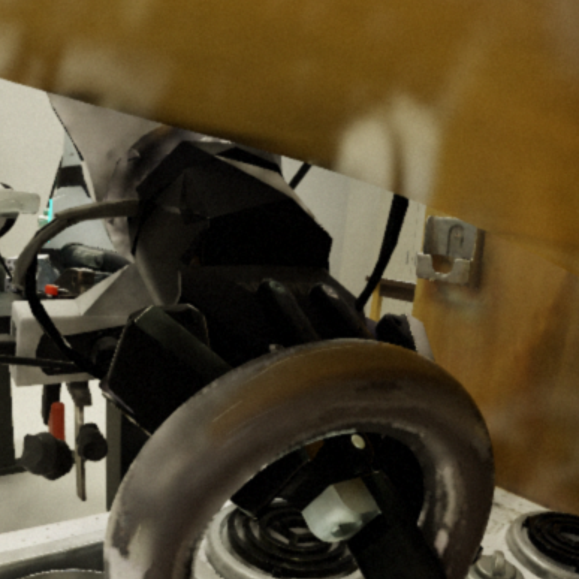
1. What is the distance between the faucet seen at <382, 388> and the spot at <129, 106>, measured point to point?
7.3 centimeters.
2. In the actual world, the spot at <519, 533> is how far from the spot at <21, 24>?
46.0 centimeters.
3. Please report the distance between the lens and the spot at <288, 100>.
8.1 centimeters.
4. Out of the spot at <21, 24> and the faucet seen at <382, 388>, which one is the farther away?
The faucet seen at <382, 388>.
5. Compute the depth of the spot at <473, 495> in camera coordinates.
10.6 centimeters.
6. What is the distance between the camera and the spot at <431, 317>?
57.4 centimeters.
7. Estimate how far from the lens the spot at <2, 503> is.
120.4 centimeters.
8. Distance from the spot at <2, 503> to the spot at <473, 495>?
153.8 centimeters.
